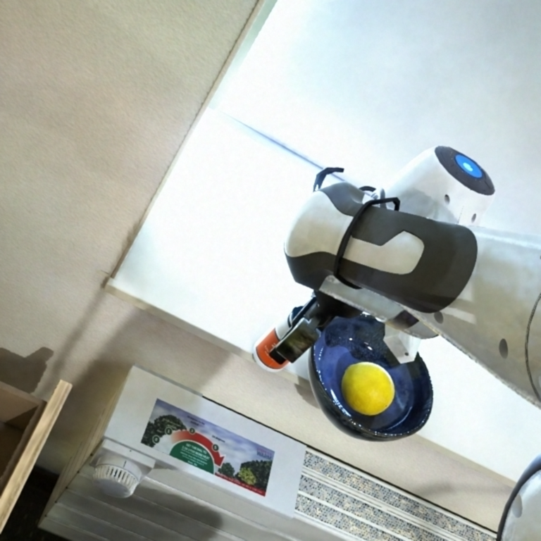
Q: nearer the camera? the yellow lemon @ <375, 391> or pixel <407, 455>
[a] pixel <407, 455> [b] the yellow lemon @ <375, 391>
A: [b] the yellow lemon @ <375, 391>
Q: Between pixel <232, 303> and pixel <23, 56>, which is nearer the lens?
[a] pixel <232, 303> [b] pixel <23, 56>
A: [b] pixel <23, 56>
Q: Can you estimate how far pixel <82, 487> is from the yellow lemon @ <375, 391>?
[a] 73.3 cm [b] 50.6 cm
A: [b] 50.6 cm
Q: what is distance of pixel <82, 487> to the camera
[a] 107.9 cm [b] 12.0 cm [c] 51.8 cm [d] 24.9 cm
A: [a] 107.9 cm
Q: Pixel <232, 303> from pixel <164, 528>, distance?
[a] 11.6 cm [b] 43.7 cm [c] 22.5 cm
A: [b] 43.7 cm
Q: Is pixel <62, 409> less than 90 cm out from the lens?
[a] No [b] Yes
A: [a] No
